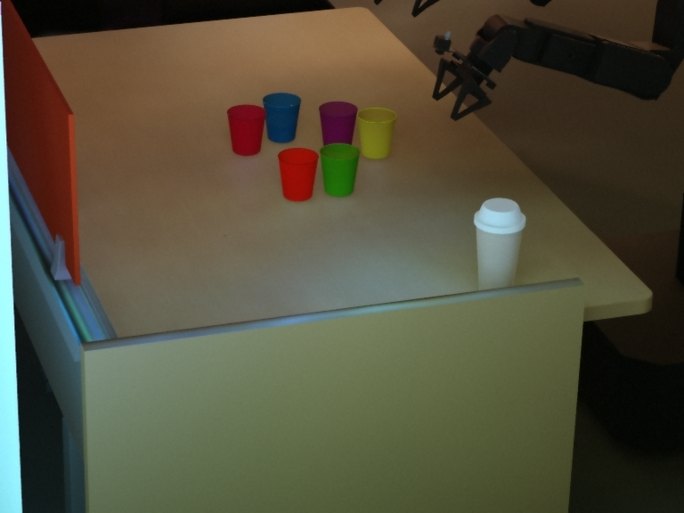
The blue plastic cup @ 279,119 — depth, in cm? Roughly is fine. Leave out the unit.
442
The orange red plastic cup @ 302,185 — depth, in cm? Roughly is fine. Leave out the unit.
419
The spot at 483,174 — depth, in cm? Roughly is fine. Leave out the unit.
434
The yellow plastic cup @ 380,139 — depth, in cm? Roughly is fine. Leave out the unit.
437
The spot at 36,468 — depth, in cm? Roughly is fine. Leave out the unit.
473
